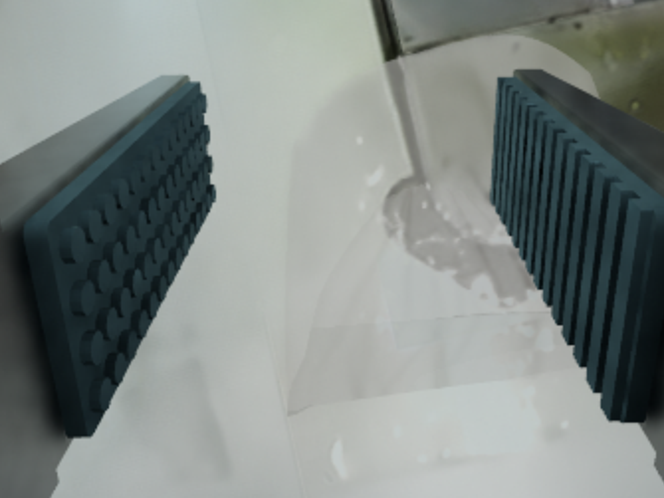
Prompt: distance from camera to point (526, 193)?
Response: I'd say 9.1 cm.

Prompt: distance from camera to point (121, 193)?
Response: I'd say 6.9 cm.

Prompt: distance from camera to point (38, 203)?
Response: I'd say 5.8 cm.

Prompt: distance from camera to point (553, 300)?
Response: I'd say 8.0 cm.

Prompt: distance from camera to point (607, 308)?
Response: I'd say 6.3 cm.

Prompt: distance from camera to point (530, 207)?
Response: I'd say 9.1 cm.

